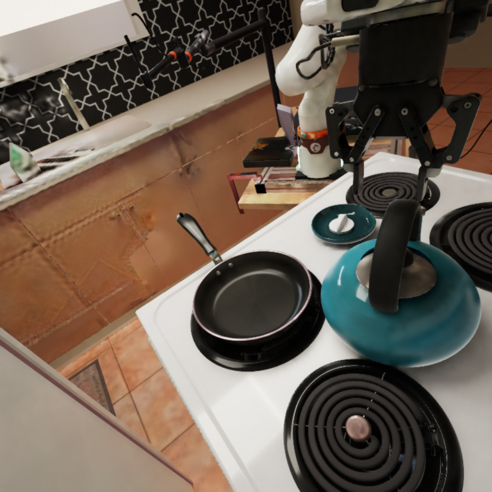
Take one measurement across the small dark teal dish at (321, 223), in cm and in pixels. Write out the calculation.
True span ≈ 12.8 cm
Edge pixels: (311, 223), (376, 223)
Apparent span = 376 − 311 = 65 px
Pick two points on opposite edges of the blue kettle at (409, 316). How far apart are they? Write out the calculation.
True span ≈ 18.1 cm
Edge pixels: (361, 242), (439, 361)
Apparent span = √((439 − 361)² + (361 − 242)²) = 142 px
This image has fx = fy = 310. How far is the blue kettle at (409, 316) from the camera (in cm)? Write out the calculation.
Depth = focal length × true span / apparent span = 310 × 18.1 / 142 = 39.5 cm
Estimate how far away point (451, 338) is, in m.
0.364
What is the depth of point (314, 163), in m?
1.054
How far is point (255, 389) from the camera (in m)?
0.443
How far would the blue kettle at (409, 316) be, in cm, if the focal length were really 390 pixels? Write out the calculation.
Depth = focal length × true span / apparent span = 390 × 18.1 / 142 = 49.7 cm
